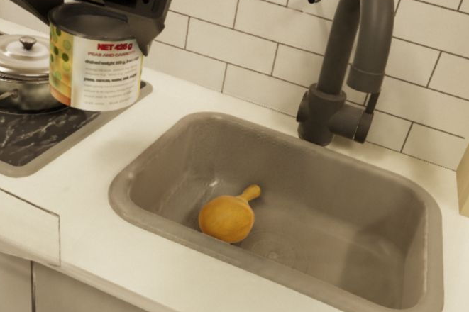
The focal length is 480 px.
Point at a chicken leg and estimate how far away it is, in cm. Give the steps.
Location: (217, 224)
Endpoints: (225, 195), (241, 240)
Size in pixels = sqrt((241 - 225)**2 + (240 - 195)**2) = 48 px
Real size ~ 4.1 cm
Depth = focal length * real size / size in pixels = 480 * 4.1 / 48 = 41.0 cm
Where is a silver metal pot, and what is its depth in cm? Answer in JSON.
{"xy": [7, 94], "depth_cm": 38.3}
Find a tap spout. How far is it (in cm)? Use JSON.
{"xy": [355, 2], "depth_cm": 39.4}
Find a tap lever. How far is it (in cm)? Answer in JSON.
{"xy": [360, 130], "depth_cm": 44.5}
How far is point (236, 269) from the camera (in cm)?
30.8
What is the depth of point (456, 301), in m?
0.321
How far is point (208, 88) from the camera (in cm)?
53.1
